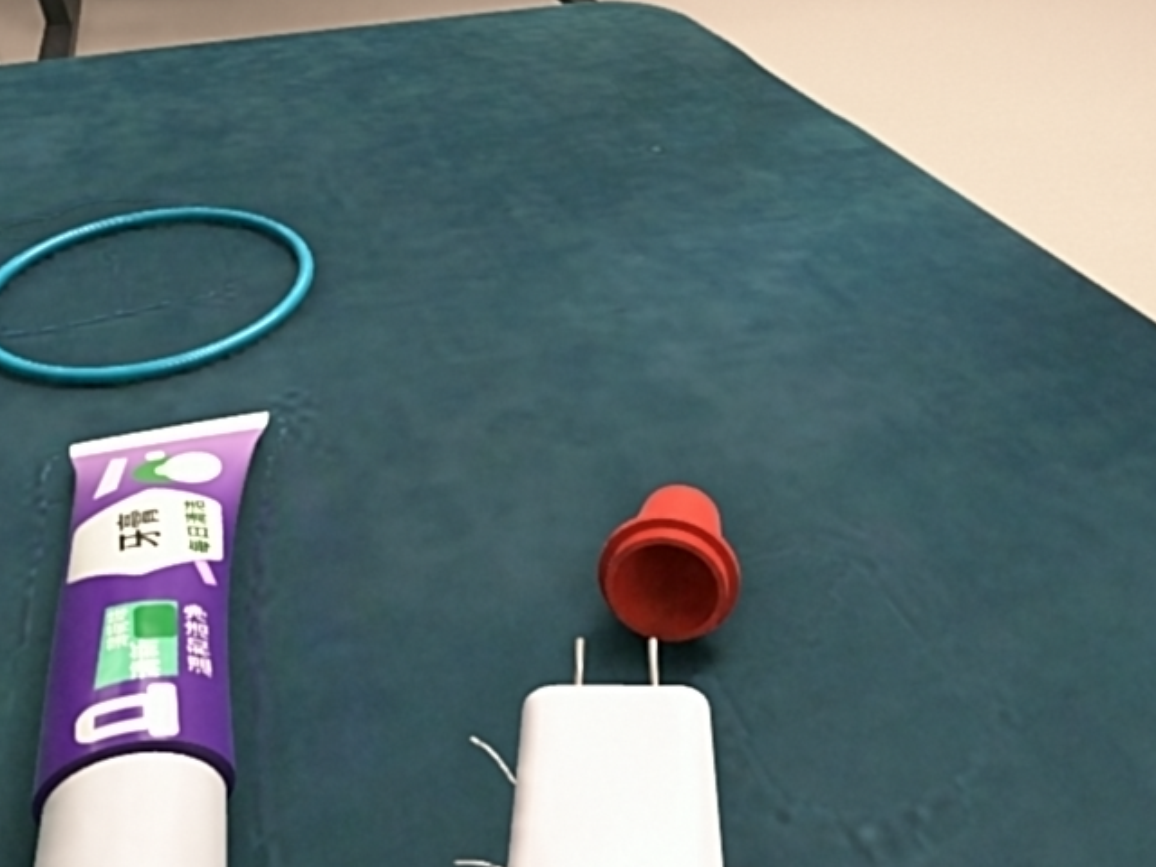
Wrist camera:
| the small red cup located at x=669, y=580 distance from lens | 25.1 cm |
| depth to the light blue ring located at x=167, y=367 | 32.2 cm |
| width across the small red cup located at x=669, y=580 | 3.4 cm |
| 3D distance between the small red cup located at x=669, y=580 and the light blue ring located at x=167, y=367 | 18.3 cm |
